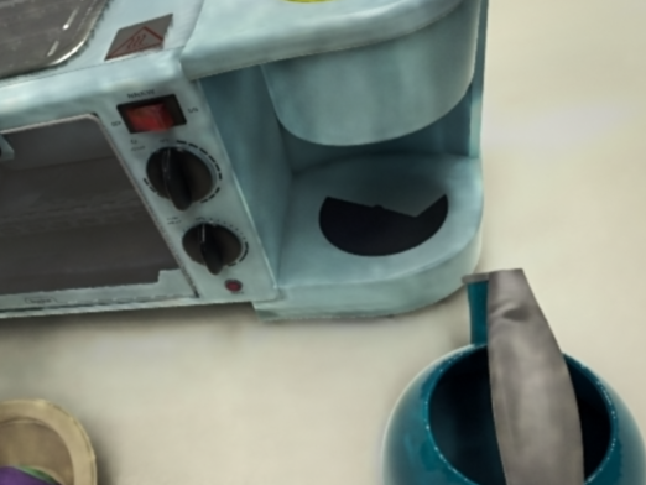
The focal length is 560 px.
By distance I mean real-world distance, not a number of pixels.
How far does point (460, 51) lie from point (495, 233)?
0.176 metres

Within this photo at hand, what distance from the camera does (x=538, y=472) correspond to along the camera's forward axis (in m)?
0.194

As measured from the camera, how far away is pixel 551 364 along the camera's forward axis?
0.207 meters

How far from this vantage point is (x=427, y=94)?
0.911 feet

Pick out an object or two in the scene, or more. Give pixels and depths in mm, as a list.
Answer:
- light blue toaster oven (274, 17): 251 mm
- teal kettle (465, 458): 313 mm

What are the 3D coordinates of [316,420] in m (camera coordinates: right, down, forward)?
(-0.006, 0.112, 0.344)

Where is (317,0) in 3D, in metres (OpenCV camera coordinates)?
(-0.005, -0.098, 0.252)

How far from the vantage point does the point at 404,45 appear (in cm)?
25.5

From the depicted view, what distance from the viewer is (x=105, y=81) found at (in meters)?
0.262

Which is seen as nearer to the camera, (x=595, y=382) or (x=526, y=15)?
(x=595, y=382)

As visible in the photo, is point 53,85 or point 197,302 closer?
point 53,85

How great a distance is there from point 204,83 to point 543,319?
177 mm

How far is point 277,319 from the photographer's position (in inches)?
15.85

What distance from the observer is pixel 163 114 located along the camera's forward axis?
0.266 m

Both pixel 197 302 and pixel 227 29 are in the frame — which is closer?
pixel 227 29

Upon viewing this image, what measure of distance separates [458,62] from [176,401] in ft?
0.863

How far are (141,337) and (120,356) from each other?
22 millimetres

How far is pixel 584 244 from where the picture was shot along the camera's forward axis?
15.85 inches
